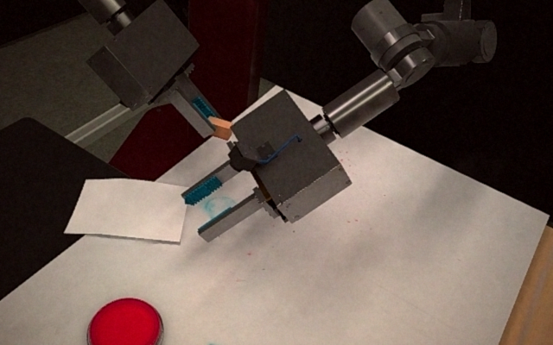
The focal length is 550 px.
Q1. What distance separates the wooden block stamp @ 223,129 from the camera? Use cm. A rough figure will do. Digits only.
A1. 76

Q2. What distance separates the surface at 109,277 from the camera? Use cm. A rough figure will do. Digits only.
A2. 66

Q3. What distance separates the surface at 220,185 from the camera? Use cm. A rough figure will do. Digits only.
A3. 67

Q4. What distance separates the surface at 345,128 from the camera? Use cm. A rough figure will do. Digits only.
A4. 63

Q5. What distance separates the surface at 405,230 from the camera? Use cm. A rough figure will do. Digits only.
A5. 78

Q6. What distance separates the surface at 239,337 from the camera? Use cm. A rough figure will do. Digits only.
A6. 63

